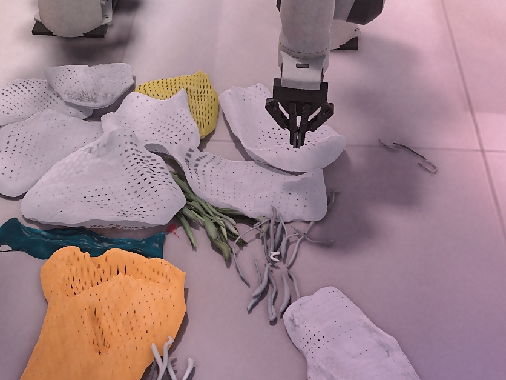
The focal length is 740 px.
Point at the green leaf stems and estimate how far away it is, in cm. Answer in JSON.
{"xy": [211, 225], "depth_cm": 135.0}
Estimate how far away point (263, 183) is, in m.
1.416
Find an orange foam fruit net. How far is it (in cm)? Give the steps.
Location: (75, 348)
Endpoints: (46, 312), (182, 318)
Span in the image = sqrt((182 - 46)^2 + (318 - 312)^2) = 136 px
Actual span: about 21.6 cm
Depth = focal length * actual span / span in the image = 740 * 21.6 / 136 = 117.5 cm
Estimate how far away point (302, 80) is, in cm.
119.6
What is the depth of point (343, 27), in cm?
177.1
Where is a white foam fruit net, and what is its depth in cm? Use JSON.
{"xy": [369, 333], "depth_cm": 119.5}
